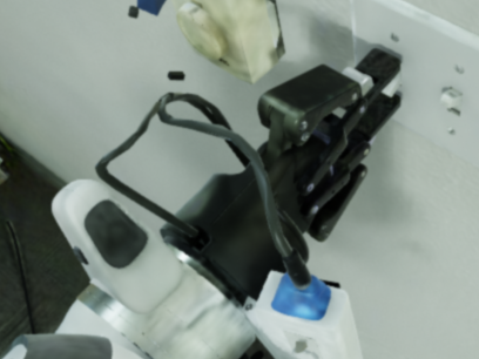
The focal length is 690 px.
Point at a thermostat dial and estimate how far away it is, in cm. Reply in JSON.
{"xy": [189, 15], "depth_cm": 47.7}
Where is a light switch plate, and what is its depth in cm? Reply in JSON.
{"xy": [417, 38], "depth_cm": 40.6}
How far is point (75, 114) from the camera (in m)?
1.150
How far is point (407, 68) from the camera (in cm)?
43.5
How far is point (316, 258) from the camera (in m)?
0.883
